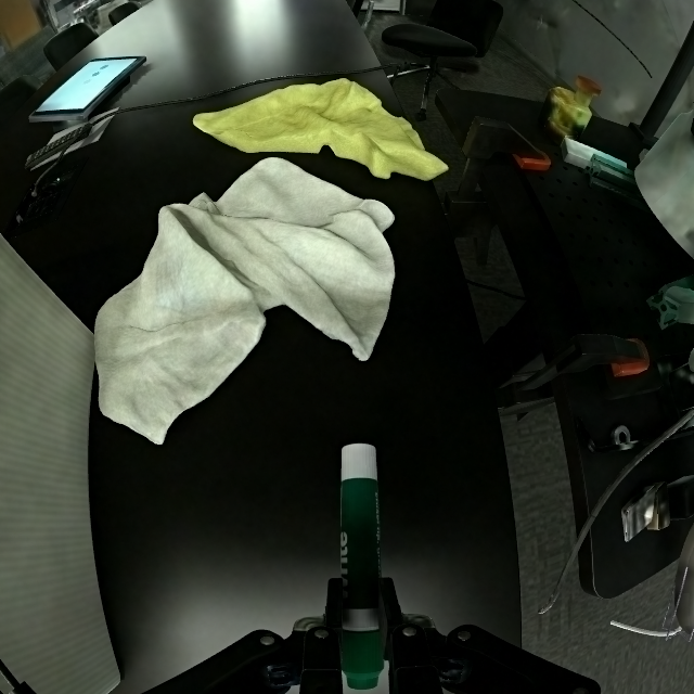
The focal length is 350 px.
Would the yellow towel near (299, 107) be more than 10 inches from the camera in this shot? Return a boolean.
true
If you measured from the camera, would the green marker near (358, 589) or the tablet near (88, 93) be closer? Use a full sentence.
Of the two, the green marker near (358, 589) and the tablet near (88, 93), the one nearest the camera is the green marker.
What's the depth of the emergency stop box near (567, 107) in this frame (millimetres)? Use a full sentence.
The emergency stop box near (567, 107) appears at a camera distance of 307 millimetres.
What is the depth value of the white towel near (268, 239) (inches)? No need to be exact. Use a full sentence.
The white towel near (268, 239) appears at a camera distance of 12 inches.
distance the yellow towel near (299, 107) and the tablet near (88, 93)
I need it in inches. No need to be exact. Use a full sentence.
The yellow towel near (299, 107) and the tablet near (88, 93) are 21 inches apart.
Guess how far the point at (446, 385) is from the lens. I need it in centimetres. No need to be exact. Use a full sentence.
The z-distance from the camera to the point at (446, 385) is 29 centimetres.
